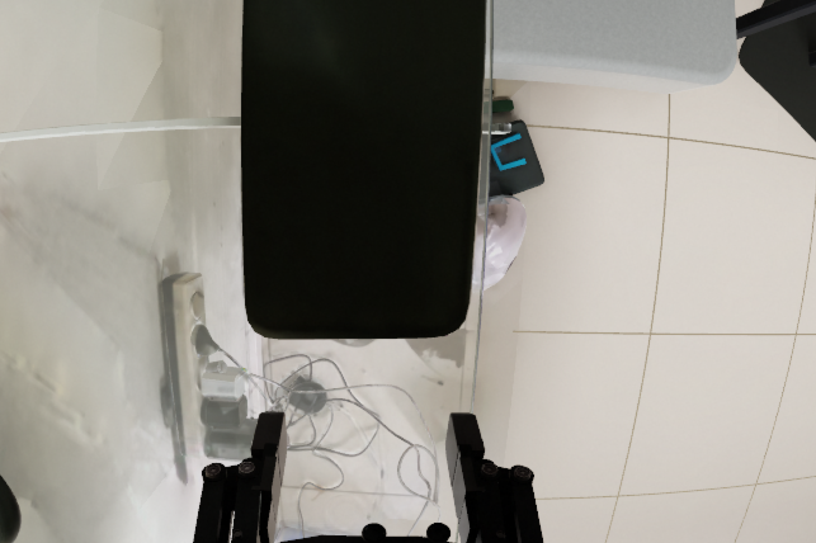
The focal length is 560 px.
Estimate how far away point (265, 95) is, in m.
0.177
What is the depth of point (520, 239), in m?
0.964
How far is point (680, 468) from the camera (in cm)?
115.0
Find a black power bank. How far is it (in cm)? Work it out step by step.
Location: (344, 123)
Opposite edges: (241, 115), (483, 115)
Apparent size = 483 − 241 = 242 px
Actual size ≈ 8.0 cm
Distance from the camera = focal length × actual size / apparent size = 560 × 8.0 / 242 = 18.5 cm
